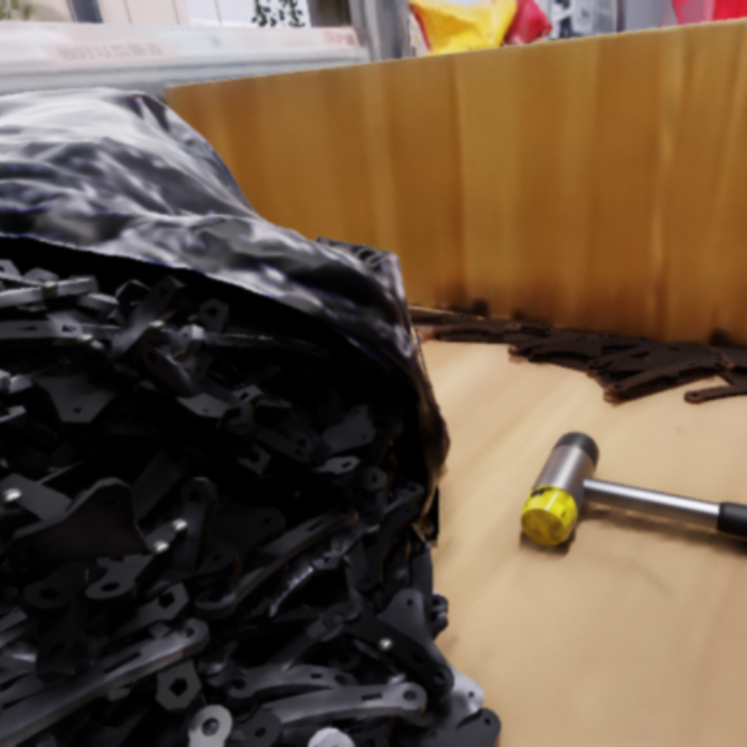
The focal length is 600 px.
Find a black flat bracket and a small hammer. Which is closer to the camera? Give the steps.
Black flat bracket: pixel (405, 680), depth ≈ 18.2 cm
Small hammer: pixel (581, 452), depth ≈ 28.8 cm
Depths: 18.2 < 28.8
Closer to the camera: black flat bracket
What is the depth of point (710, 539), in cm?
26.1
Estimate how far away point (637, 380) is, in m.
0.374
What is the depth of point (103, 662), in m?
0.137
